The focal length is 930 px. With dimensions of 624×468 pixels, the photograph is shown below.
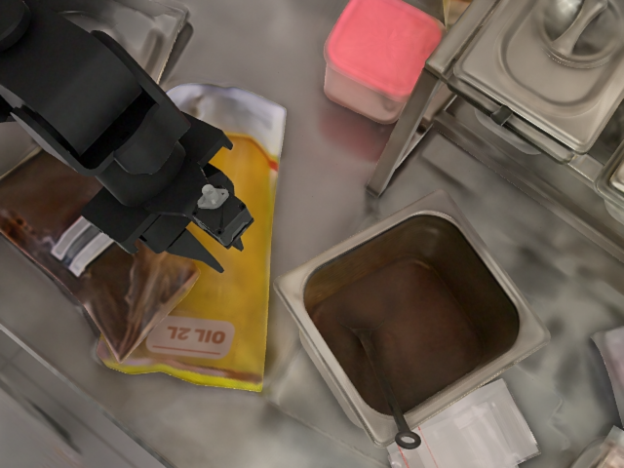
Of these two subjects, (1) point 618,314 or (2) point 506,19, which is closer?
(2) point 506,19

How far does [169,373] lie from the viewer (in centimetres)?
78.3

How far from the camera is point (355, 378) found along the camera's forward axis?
0.80 meters

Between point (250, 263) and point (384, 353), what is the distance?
0.467 ft

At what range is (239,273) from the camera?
81.7 centimetres

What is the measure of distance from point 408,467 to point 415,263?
0.18 m

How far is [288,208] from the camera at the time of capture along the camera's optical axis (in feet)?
2.90

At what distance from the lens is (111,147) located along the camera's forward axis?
0.58 m

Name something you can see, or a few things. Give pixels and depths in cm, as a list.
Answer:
- steel rack [400,142]: 79.9 cm
- steel sauce pan [431,304]: 83.6 cm
- long handled spoon [362,333]: 81.2 cm

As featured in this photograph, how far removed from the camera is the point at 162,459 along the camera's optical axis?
789mm

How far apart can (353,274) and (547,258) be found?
0.21 m

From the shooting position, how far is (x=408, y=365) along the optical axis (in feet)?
2.67

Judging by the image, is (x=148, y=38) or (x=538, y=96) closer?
(x=538, y=96)

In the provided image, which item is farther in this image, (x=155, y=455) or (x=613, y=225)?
(x=613, y=225)

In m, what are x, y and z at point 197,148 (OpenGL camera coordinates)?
(-0.077, 0.057, -0.626)

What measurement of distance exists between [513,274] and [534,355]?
0.262ft

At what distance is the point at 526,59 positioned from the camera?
68.0 cm

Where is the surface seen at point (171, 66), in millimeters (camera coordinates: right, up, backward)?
(-140, 166, -927)
